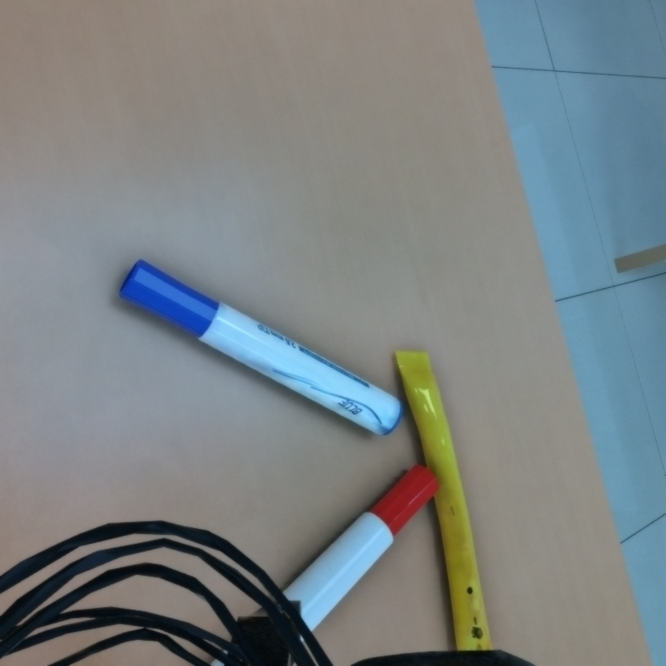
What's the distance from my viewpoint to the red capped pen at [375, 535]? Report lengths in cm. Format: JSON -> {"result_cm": 25.3}
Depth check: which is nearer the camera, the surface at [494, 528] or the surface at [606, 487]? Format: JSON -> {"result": "surface at [494, 528]"}
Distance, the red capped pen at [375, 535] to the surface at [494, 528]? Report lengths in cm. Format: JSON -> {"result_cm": 8.6}
